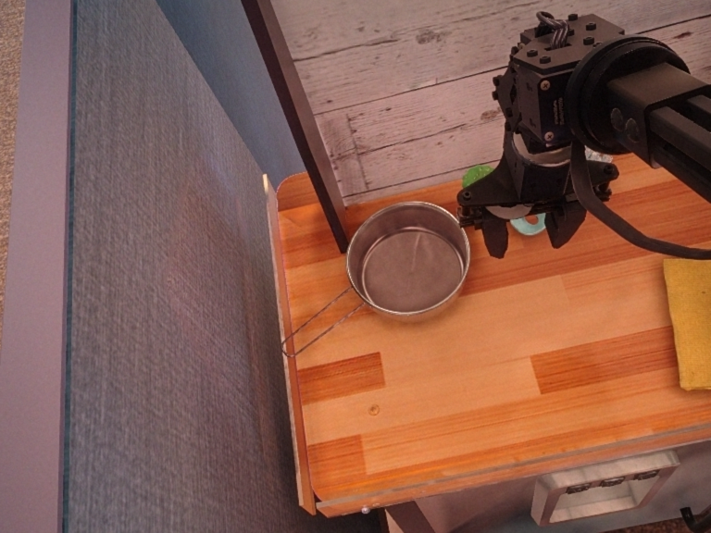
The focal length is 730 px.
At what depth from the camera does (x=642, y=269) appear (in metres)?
0.545

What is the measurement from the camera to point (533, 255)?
56.7 centimetres

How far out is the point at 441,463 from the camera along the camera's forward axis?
19.90 inches

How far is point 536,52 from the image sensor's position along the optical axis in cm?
31.1

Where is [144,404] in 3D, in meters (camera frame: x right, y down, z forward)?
(-0.107, 0.070, 0.371)

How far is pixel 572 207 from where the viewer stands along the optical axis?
46.4 cm

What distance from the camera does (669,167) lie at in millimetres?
252

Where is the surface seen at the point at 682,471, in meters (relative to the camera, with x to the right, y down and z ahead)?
(0.296, 0.185, 0.662)

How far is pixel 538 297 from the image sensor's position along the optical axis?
1.805ft

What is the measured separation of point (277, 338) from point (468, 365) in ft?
0.648

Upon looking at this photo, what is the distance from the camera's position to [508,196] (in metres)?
0.453

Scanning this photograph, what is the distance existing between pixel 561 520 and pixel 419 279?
0.324m

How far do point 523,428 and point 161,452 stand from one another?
25.3 cm

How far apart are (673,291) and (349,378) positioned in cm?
24.2

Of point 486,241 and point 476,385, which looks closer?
point 486,241

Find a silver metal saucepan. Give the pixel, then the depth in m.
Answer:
[388, 266], 0.584 m

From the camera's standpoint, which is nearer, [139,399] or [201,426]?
[139,399]

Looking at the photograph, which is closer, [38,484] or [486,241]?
[38,484]
